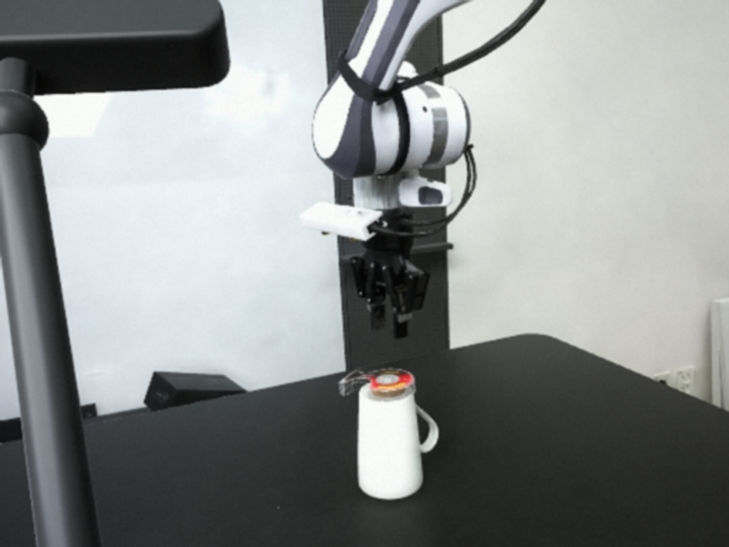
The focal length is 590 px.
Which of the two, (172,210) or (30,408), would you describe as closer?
(30,408)

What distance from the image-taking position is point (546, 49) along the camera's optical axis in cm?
162.3

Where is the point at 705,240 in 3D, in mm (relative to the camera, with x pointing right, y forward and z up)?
(1141, 1969, 112)

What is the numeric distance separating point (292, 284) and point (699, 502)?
40.21 inches

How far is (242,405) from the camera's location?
1024 millimetres

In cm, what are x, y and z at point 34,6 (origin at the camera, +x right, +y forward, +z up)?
(-13.7, 24.5, 11.1)

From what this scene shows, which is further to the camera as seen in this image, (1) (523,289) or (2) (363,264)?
(1) (523,289)

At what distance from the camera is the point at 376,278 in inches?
31.98

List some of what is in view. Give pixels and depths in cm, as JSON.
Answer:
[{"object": "white mug", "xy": [378, 466], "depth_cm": 72.9}, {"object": "clear tape dispenser", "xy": [390, 381], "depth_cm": 75.0}]

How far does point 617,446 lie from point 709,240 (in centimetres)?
144.7

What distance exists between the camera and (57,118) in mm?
1251

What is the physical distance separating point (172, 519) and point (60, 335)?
60.1 cm

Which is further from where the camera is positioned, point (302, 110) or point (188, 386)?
point (302, 110)

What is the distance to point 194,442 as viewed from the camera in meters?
0.905

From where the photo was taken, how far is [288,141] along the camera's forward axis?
4.685 ft

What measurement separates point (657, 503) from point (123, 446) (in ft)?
2.450

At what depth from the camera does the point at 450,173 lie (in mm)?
1595

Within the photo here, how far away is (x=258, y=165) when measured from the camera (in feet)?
4.641
